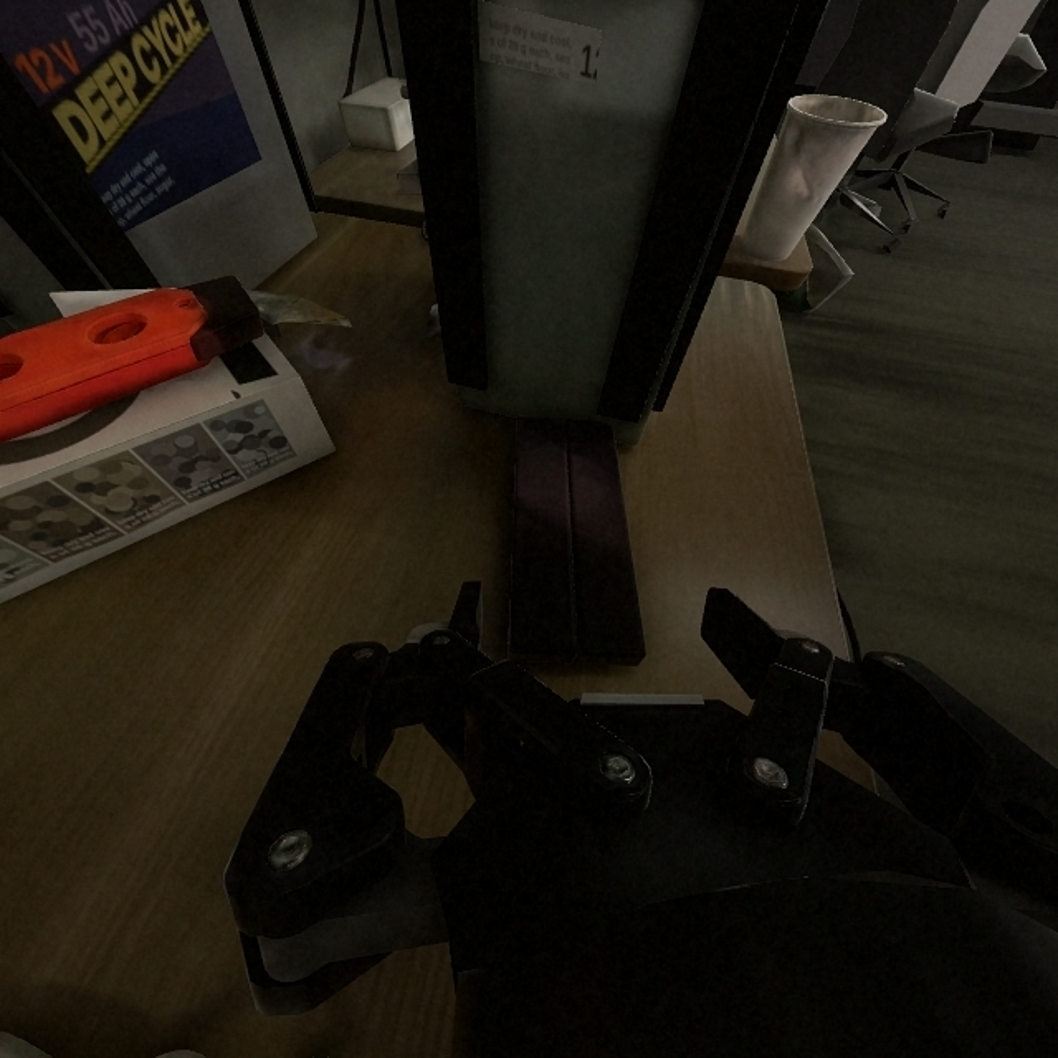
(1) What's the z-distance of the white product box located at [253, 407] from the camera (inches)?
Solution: 8.5 in
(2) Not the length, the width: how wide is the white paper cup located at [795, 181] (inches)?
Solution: 2.7 in
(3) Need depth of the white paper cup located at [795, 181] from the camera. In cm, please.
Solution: 38.1 cm
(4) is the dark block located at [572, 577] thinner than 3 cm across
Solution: no
